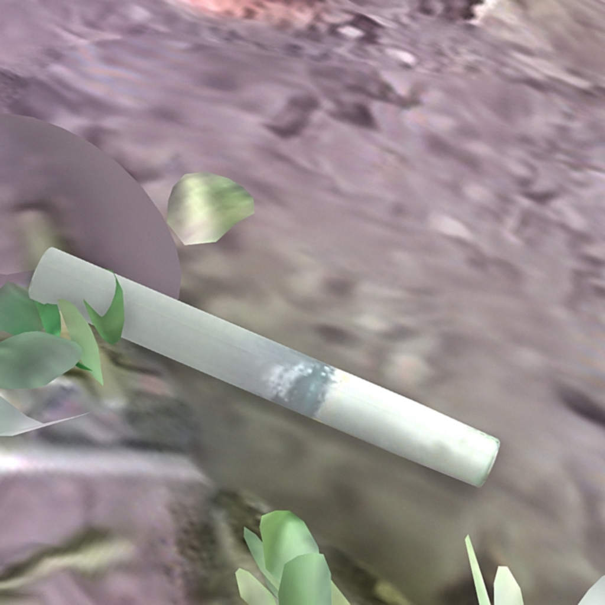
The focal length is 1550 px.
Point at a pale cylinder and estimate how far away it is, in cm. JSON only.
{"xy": [286, 382], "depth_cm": 40.5}
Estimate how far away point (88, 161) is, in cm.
46.7
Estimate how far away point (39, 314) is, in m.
0.414
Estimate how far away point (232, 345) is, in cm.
40.5
